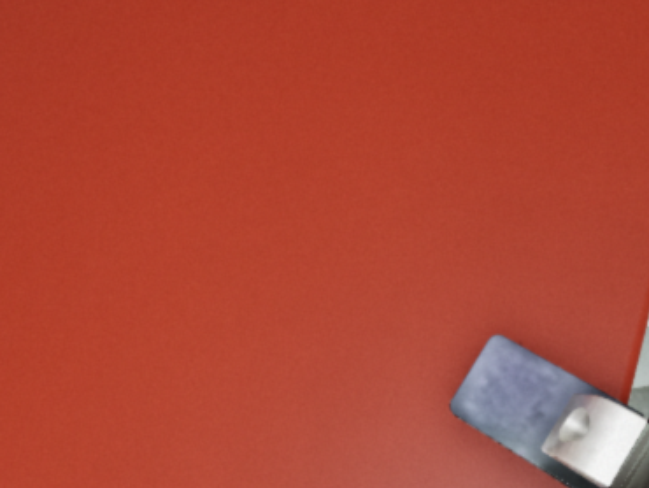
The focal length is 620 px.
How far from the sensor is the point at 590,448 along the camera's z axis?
0.109 meters

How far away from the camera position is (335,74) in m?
0.186

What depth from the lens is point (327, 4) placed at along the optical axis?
0.196m

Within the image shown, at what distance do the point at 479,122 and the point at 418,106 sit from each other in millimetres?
18

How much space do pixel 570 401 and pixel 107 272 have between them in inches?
5.08

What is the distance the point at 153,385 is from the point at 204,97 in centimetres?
8.5

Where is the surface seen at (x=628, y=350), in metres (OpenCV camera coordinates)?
(0.069, 0.024, 0.130)

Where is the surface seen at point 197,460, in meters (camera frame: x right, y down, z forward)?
(-0.031, 0.054, 0.153)

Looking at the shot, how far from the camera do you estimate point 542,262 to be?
0.145m

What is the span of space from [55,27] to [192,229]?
0.093 metres

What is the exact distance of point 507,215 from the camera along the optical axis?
0.152m

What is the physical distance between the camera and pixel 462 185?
6.28 inches

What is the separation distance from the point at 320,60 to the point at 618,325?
112 mm

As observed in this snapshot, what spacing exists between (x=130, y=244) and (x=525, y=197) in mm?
109

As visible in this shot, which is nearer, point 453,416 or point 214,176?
point 453,416

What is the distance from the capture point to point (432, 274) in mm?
152

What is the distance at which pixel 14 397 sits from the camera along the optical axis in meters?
0.177

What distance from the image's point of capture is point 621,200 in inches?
5.68

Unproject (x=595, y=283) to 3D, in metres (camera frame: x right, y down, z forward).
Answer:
(0.064, 0.009, 0.138)
